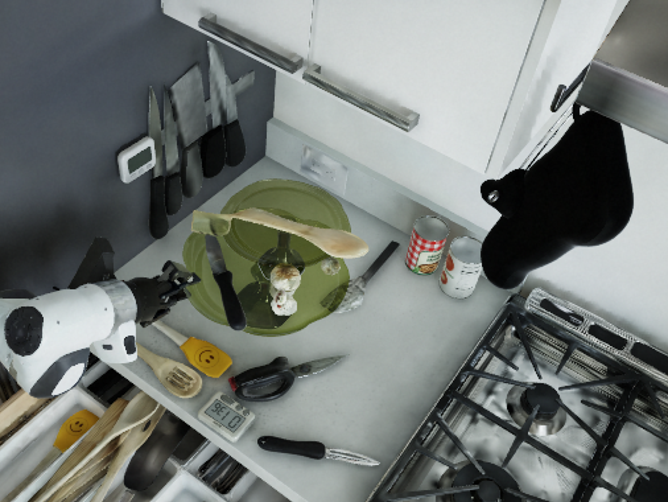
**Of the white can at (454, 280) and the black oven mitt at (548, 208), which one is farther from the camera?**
The white can

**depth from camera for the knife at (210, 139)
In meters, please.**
1.46 meters

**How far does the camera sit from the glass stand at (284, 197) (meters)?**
1.30 meters

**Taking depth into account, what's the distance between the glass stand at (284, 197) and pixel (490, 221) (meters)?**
0.44 meters

